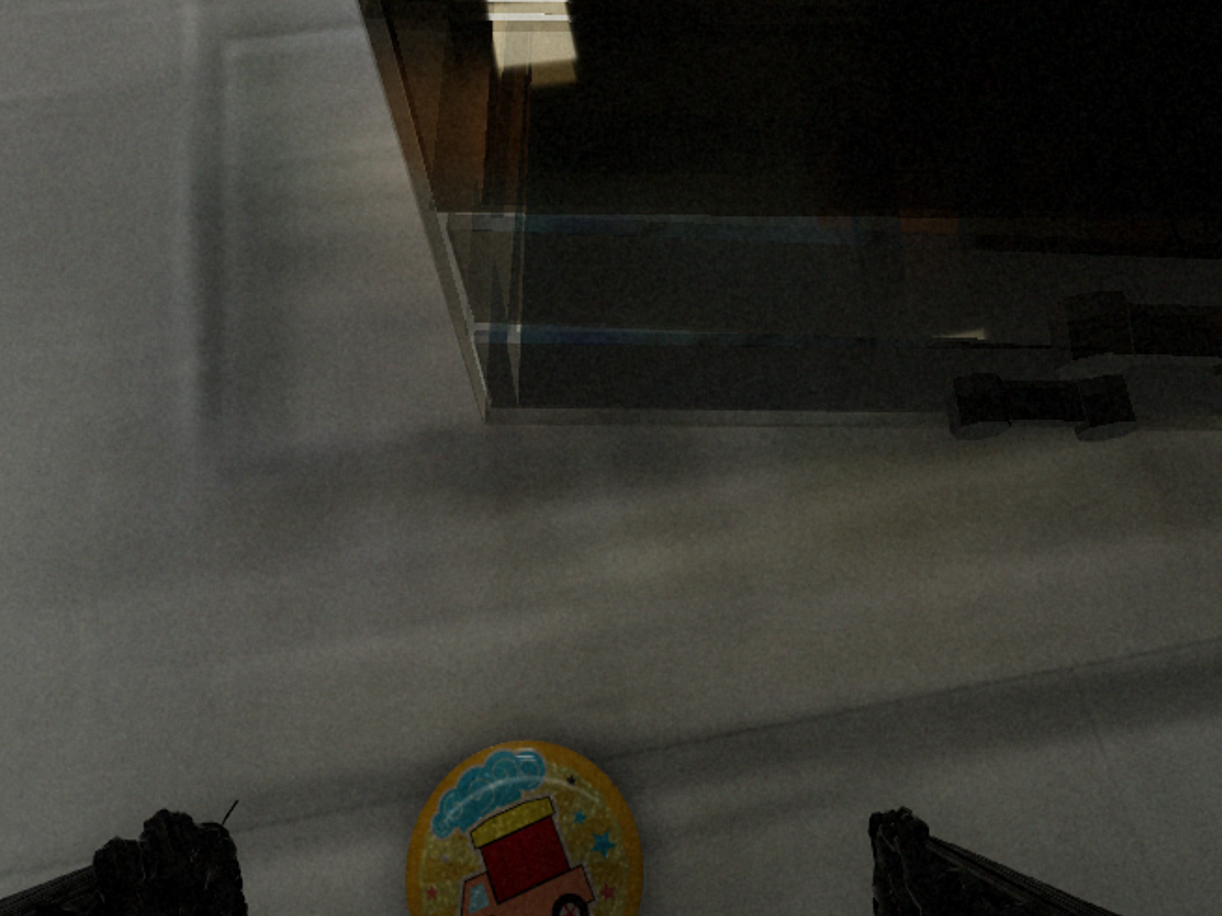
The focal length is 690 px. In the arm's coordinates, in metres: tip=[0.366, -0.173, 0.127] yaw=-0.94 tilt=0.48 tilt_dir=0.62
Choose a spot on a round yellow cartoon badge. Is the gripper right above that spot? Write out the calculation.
Round yellow cartoon badge: at (540, 849)
Where the gripper would land: (558, 814)
Gap right in the image: about -0.003 m
Gap up in the image: about -0.005 m
Image right, in the arm's axes = (cos(yaw), sin(yaw)) = (cos(-0.94), sin(-0.94)) = (0.590, -0.808)
Image up, in the arm's axes = (-sin(yaw), cos(yaw)) = (0.808, 0.590)
Move = gap right * image right + gap up * image up = -0.003 * (0.590, -0.808) + (-0.005) * (0.808, 0.590) = (-0.006, -0.001) m
Target = tip + move = (0.366, -0.173) + (-0.006, -0.001) = (0.360, -0.174) m
Length of the move = sqrt((-0.006)^2 + (-0.001)^2) = 0.006 m
Lined up (within 0.02 m)? 0.006 < 0.02, so yes
